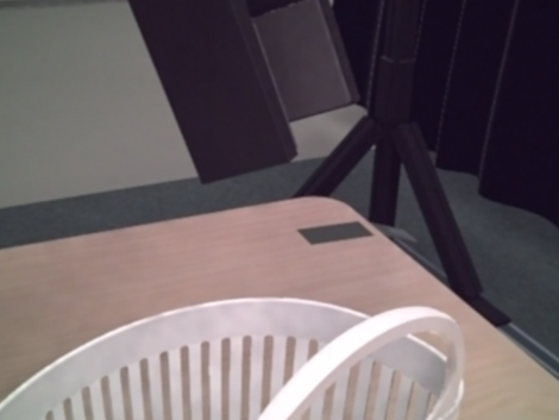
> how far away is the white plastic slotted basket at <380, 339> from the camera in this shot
Maybe 17.7 cm.
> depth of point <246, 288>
Its depth is about 46.2 cm.
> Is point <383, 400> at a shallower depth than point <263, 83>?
No.
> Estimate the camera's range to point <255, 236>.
51.7 cm, roughly.
